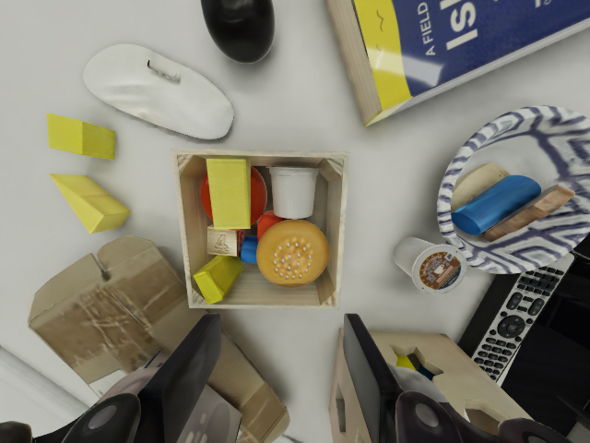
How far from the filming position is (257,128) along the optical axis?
0.591 ft

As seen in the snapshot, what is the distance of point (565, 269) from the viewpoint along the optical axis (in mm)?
186

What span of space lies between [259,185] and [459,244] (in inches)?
7.69

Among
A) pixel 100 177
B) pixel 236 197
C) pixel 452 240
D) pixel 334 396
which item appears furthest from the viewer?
pixel 334 396

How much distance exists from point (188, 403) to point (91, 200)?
21.5cm

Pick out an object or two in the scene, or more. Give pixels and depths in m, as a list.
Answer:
- orange round toy (300, 244): 0.153 m
- small yellow block (210, 276): 0.145 m
- blue block (523, 192): 0.155 m
- small cup (419, 254): 0.159 m

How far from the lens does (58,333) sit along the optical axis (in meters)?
0.173

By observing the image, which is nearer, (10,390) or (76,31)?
(76,31)

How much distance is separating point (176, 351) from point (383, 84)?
0.201 metres

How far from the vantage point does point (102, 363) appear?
0.178 meters

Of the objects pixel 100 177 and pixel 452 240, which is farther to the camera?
pixel 100 177

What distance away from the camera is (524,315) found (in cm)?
19.7

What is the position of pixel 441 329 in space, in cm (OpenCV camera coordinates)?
(19.0, 13.9, 22.5)

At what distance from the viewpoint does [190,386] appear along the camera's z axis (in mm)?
61

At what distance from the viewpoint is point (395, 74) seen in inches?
5.25

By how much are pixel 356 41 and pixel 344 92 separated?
0.038 m

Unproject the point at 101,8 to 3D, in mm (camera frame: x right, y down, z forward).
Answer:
(-179, -197, 161)

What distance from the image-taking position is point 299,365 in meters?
0.237
